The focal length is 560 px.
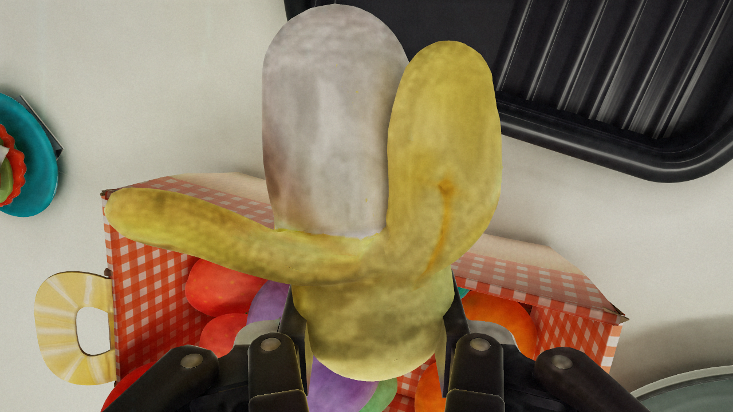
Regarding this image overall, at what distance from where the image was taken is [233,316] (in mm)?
330

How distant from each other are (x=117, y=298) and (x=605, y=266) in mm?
285

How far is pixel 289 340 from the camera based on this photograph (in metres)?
0.14

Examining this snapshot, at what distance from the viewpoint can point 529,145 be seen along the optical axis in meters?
0.32

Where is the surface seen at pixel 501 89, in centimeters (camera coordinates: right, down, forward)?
(7.5, -6.5, 31.0)

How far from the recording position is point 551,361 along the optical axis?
0.13 meters

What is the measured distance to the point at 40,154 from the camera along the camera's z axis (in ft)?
1.39

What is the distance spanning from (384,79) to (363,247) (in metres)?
0.04

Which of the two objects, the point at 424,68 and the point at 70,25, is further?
the point at 70,25

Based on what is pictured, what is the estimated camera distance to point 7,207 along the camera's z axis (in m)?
0.44

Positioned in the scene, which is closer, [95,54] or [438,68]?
[438,68]

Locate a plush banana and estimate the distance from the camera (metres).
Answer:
[374,269], 0.129 metres

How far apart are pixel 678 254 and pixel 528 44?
5.75 inches

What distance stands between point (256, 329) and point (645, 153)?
218 mm

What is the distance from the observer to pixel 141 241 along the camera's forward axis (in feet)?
0.44

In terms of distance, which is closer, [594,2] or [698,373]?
[594,2]

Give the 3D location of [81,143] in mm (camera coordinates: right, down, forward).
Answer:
(-212, -46, 412)

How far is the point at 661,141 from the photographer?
293 millimetres
